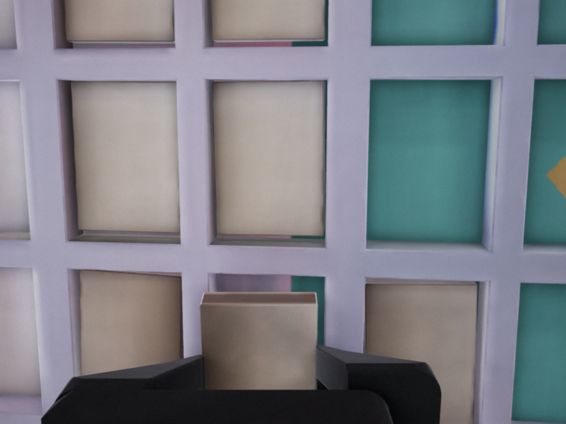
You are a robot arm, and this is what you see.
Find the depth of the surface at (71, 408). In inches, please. 4.9
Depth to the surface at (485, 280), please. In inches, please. 8.0
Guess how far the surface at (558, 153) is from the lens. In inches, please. 8.2
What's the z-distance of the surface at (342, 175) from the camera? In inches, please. 7.9
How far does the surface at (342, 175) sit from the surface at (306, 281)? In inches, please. 1.8
